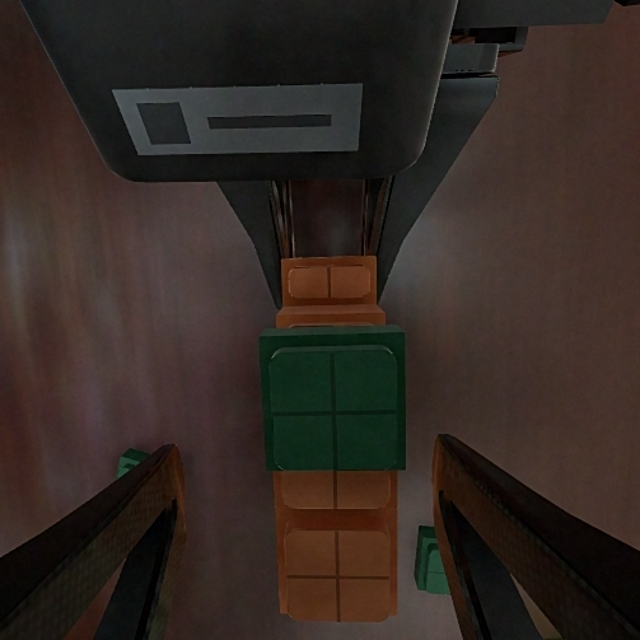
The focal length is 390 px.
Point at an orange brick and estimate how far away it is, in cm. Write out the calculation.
Pixel: (336, 545)
Opposite edges: (277, 564), (396, 564)
Size in pixels = 396 − 277 = 119 px
Physical size ≈ 3.1 cm
Depth = focal length × physical size ÷ size in pixels = 390 × 3.1 ÷ 119 = 10.2 cm
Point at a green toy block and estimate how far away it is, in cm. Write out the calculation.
Pixel: (308, 377)
Opposite edges: (331, 327), (333, 470)
Size in pixels = √((333 − 331)² + (470 − 327)²) = 143 px
Physical size ≈ 3.0 cm
Depth = focal length × physical size ÷ size in pixels = 390 × 3.0 ÷ 143 = 8.2 cm
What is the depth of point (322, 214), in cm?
19.1
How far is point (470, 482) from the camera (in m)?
0.07
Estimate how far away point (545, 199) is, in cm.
18.5
